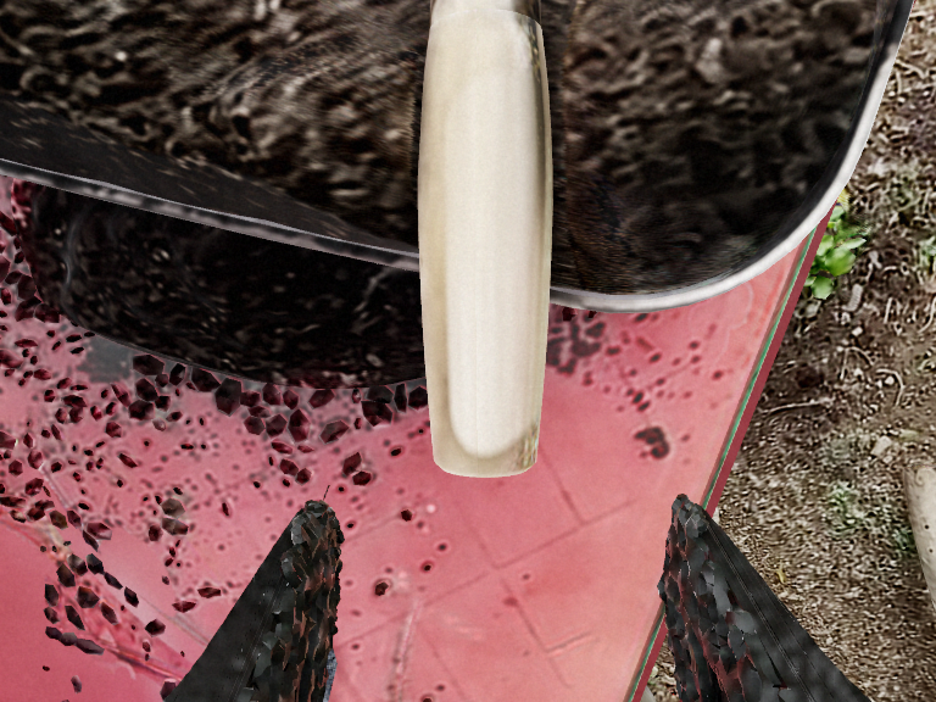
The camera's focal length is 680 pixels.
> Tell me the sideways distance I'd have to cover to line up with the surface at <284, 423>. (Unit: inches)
3.2in to the left.
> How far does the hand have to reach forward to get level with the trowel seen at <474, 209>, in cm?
The trowel seen at <474, 209> is 7.1cm ahead.
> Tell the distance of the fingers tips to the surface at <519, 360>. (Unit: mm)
Something like 53mm.
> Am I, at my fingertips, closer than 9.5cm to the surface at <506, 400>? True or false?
True
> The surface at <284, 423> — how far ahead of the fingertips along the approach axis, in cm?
Something like 12.4cm.
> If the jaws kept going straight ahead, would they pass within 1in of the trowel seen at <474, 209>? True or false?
True
